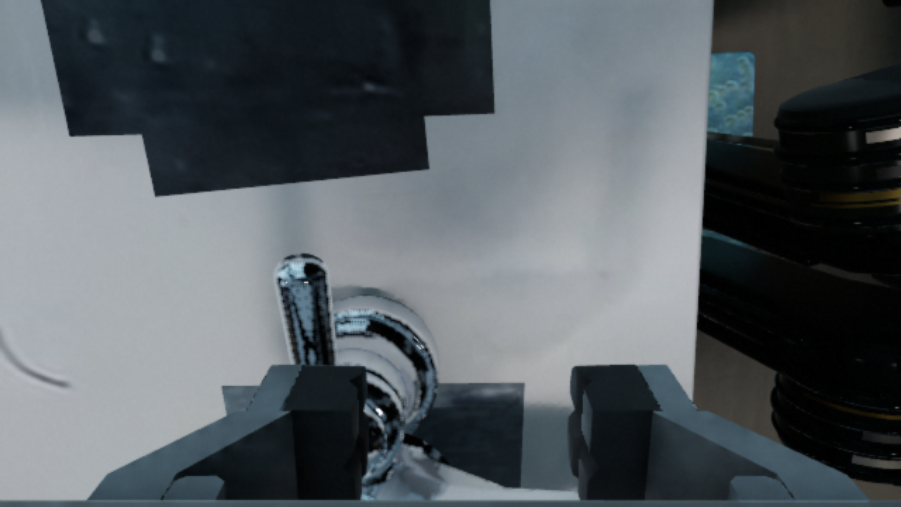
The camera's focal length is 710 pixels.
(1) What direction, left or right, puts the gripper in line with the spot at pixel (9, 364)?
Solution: That's left.
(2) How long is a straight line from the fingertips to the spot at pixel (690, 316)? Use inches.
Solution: 7 in.
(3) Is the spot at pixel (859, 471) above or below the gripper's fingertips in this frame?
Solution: In the frame, the spot at pixel (859, 471) is below the gripper's fingertips.
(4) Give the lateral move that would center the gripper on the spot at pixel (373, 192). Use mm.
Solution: 31 mm to the left, more or less.
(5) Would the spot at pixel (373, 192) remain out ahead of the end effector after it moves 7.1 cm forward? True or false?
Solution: true
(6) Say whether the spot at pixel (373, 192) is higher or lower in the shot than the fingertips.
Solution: The spot at pixel (373, 192) is higher in the shot.
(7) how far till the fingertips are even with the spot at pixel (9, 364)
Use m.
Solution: Around 0.15 m forward.
